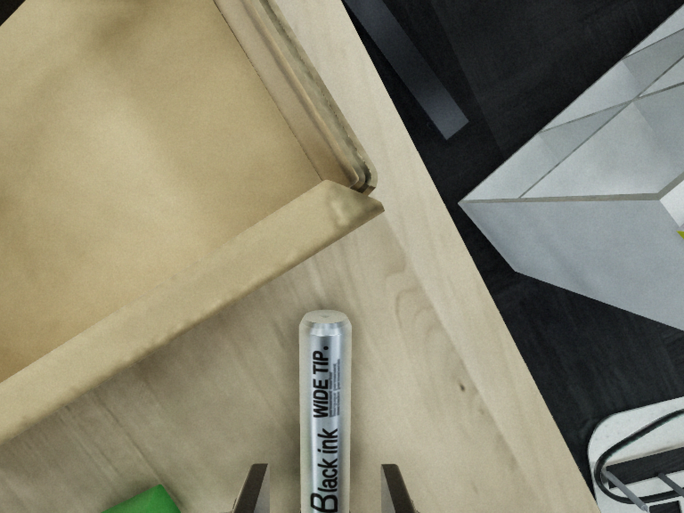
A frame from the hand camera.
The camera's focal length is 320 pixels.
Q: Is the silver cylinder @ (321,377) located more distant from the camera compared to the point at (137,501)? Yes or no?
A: no
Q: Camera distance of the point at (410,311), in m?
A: 0.140 meters
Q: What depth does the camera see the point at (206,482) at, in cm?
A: 14.8 centimeters
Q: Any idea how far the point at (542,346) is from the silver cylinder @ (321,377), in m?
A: 1.214 meters
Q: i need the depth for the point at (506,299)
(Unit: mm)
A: 1068 millimeters
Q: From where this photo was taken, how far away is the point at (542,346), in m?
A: 1.100 meters
